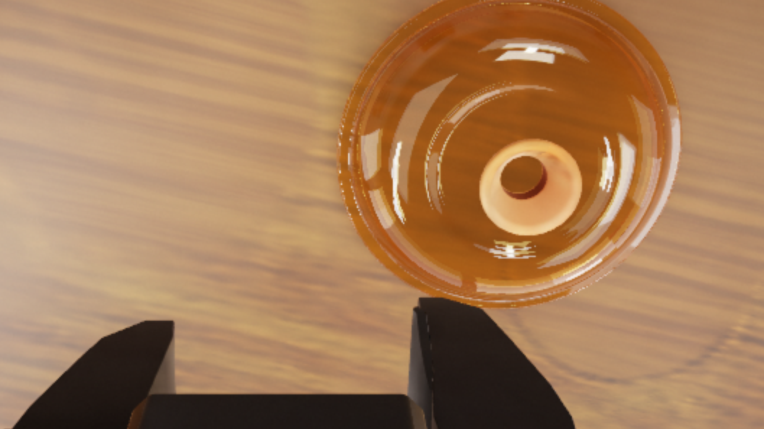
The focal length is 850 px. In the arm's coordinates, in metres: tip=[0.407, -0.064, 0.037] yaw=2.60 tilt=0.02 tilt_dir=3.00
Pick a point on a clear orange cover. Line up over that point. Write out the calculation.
Clear orange cover: pixel (468, 142)
Where the gripper would land: (296, 196)
Error right in the image ≈ 0.041 m
Error up in the image ≈ 0.021 m
Image right, in the arm's axes = (cos(yaw), sin(yaw)) = (cos(2.60), sin(2.60)) = (-0.857, 0.516)
Image up, in the arm's axes = (-sin(yaw), cos(yaw)) = (-0.516, -0.857)
Move = error right * image right + error up * image up = 0.041 * (-0.857, 0.516) + 0.021 * (-0.516, -0.857) = (-0.046, 0.003) m
New position = tip + move = (0.407, -0.064) + (-0.046, 0.003) = (0.361, -0.061) m
Length of the move = sqrt((-0.046)^2 + 0.003^2) = 0.046 m
Lined up before the move (within 0.02 m)? 0.046 >= 0.02, so no
